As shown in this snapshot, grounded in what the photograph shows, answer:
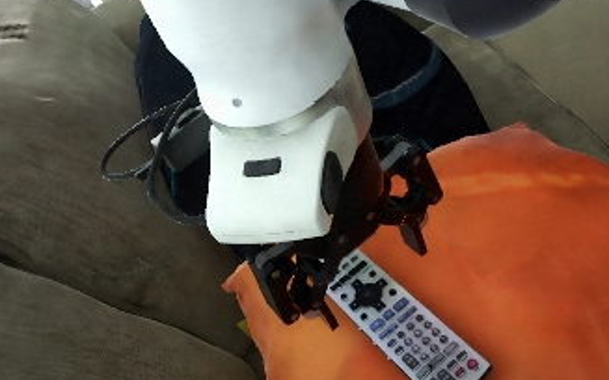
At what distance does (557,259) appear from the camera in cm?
50.3

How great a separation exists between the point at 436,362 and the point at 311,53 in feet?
0.89

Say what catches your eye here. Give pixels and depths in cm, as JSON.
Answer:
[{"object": "silver grey remote", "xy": [423, 349], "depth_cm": 47.9}]

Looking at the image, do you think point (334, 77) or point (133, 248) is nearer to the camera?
point (334, 77)

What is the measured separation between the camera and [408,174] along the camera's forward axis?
1.426ft

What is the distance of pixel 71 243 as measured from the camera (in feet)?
2.20

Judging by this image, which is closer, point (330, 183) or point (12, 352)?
point (330, 183)

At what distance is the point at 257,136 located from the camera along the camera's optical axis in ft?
1.06

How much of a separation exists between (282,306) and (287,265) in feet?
0.11

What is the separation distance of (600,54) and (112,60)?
1.36 meters

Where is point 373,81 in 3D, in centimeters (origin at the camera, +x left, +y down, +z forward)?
(-8.3, -13.2, 75.9)

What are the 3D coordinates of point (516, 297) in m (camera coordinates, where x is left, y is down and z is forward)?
(-0.168, 0.085, 0.494)

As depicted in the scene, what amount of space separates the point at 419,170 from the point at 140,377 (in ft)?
1.03

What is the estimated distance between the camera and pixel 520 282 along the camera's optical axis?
50.2 cm

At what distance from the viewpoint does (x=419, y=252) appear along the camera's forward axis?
490mm

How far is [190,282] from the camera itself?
75.8 centimetres

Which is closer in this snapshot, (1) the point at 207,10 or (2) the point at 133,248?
(1) the point at 207,10

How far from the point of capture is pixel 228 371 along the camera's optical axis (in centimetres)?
67.0
